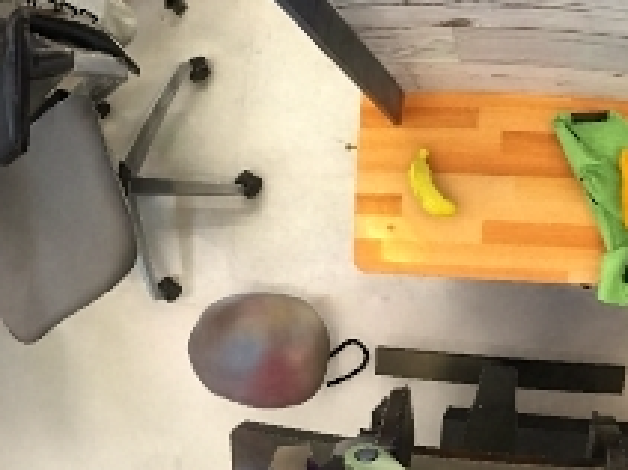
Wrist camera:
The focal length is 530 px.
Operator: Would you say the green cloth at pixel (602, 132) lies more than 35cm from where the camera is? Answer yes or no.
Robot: Yes.
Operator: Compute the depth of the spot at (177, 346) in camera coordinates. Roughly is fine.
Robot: In this image, the depth of the spot at (177, 346) is roughly 156cm.
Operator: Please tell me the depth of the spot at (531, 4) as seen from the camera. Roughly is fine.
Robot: The camera depth at the spot at (531, 4) is 38cm.
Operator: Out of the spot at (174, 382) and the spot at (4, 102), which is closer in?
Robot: Depth-wise, of the spot at (174, 382) and the spot at (4, 102), the nearer is the spot at (4, 102).
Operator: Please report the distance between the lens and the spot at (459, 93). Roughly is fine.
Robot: The spot at (459, 93) sits 67cm from the camera.
